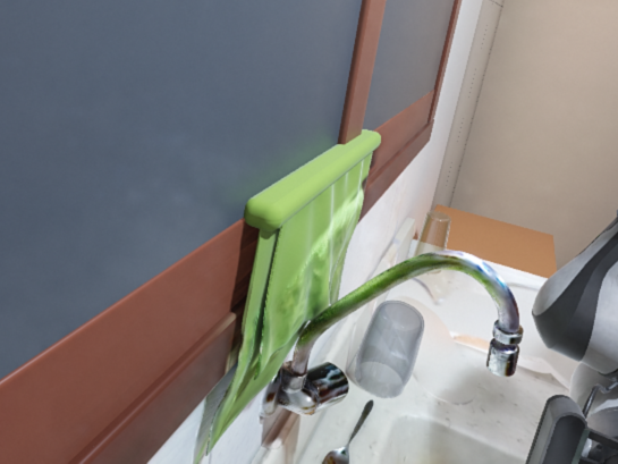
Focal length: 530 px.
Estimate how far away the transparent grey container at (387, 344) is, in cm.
72.7
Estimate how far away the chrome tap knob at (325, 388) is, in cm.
50.5
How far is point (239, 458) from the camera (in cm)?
48.8
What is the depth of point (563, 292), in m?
0.54
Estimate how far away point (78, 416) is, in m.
0.23
